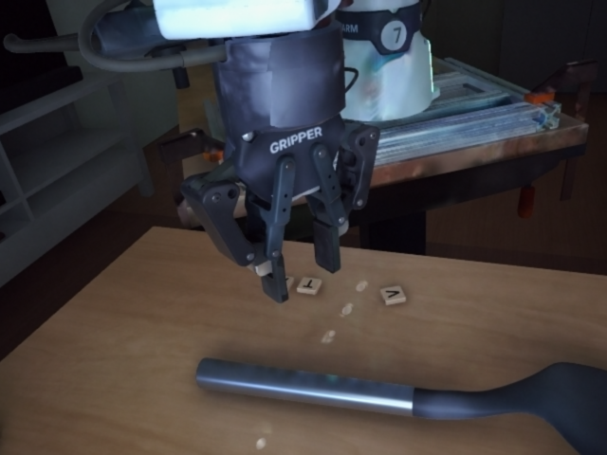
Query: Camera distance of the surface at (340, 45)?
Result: Approx. 27.3 centimeters.
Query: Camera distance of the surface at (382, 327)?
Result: Approx. 41.3 centimeters.
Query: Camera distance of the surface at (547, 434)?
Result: Approx. 31.4 centimeters.
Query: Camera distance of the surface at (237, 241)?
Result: Approx. 29.6 centimeters.
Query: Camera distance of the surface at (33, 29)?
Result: Approx. 191.0 centimeters.
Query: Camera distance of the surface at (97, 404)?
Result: Approx. 37.9 centimeters.
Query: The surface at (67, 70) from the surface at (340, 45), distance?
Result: Approx. 199.0 centimeters.
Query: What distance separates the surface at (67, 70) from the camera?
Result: Approx. 196.5 centimeters.
